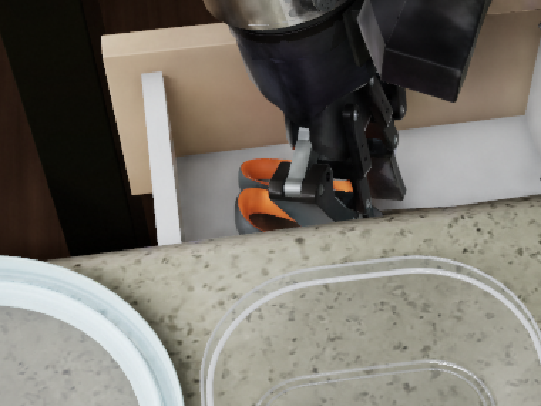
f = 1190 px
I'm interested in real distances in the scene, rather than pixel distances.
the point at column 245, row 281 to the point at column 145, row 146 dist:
22.8 cm
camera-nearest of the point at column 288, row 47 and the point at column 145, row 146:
the point at column 288, row 47
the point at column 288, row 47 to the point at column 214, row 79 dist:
15.9 cm
